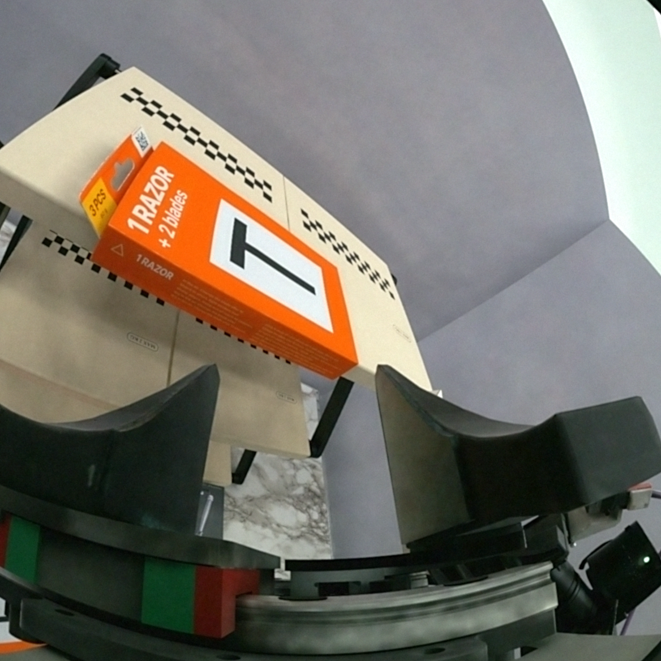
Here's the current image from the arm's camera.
Q: At what distance from the camera does the orange shaving razor box near (146, 245) appear? Answer in a sentence.
A: Measured from the camera, the orange shaving razor box near (146, 245) is 0.134 m away.
Q: At what distance from the camera does the spot at pixel (208, 464) appear? Answer in a sentence.
A: Measured from the camera, the spot at pixel (208, 464) is 0.561 m away.
Q: At what distance from the camera does the spot at pixel (193, 522) appear? Answer in a sentence.
A: Measured from the camera, the spot at pixel (193, 522) is 0.107 m away.
Q: At what distance from the camera does the spot at pixel (293, 23) appear? Answer in a sentence.
A: Measured from the camera, the spot at pixel (293, 23) is 0.316 m away.
Q: At what distance from the camera does the spot at pixel (383, 145) appear? Answer in a sentence.
A: Measured from the camera, the spot at pixel (383, 145) is 0.474 m away.
Q: At what distance from the camera does the spot at pixel (659, 386) appear? Answer in a sentence.
A: Measured from the camera, the spot at pixel (659, 386) is 0.426 m away.
Q: Compute the depth of the spot at pixel (310, 184) in camera coordinates. Answer in a sentence.
A: Along the camera's viewing axis, the spot at pixel (310, 184) is 0.518 m out.
